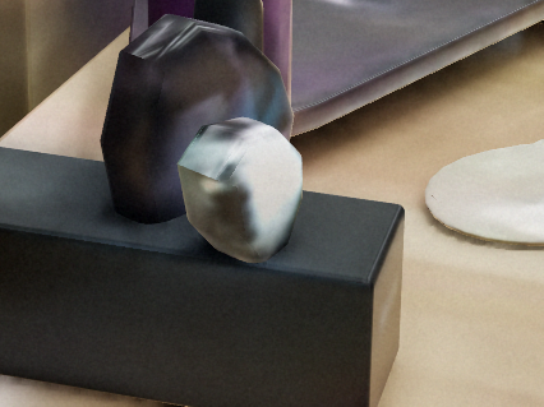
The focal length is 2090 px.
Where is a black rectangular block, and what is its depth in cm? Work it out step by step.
Location: (213, 241)
Endpoints: (150, 25), (150, 400)
Apparent size = 400 − 25 = 375 px
True size ≈ 8.8 cm
Depth = focal length × true size ÷ apparent size = 2090 × 8.8 ÷ 375 = 49.0 cm
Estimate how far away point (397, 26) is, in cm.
64.1
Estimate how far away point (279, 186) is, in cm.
46.1
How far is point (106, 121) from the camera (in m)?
0.477
